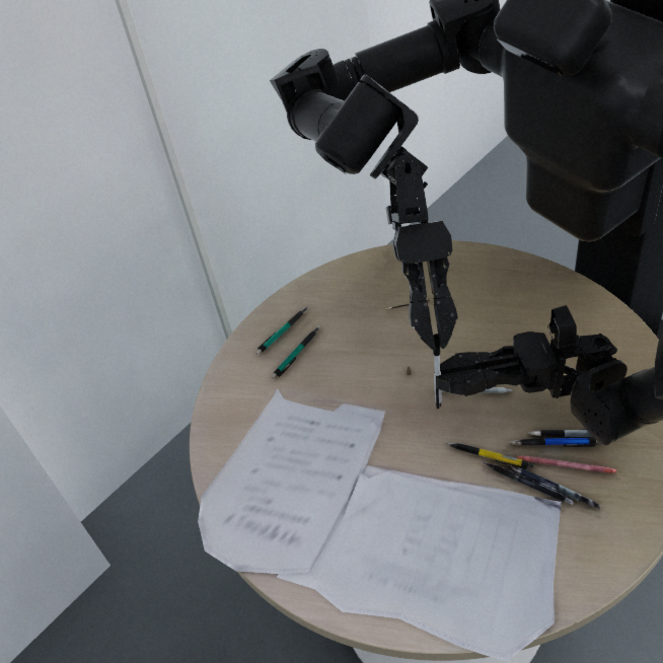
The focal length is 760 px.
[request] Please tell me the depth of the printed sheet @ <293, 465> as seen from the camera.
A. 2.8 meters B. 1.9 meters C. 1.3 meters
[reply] C
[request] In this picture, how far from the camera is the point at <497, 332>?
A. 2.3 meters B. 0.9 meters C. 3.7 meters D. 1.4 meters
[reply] D
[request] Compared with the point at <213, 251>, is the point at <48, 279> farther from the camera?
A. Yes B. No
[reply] B
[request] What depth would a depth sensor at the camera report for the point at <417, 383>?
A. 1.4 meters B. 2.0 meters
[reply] A
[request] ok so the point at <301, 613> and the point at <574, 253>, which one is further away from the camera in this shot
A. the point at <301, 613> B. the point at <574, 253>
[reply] B
